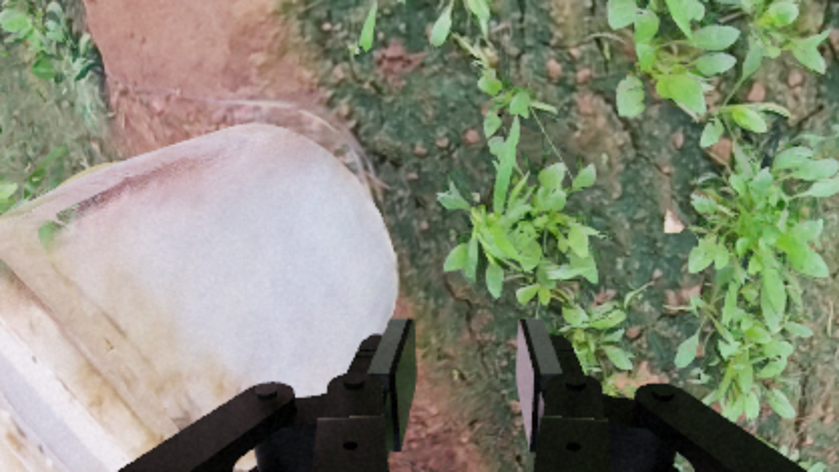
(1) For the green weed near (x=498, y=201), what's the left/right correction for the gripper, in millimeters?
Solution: right 18 mm
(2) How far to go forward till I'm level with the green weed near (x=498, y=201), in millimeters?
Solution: 206 mm
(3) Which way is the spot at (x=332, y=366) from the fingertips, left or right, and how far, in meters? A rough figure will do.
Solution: left 0.08 m
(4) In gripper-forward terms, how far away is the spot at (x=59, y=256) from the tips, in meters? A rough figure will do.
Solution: 0.03 m
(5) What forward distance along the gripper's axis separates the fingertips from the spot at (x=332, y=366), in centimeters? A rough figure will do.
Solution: 12 cm
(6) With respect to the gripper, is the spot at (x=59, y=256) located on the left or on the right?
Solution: left
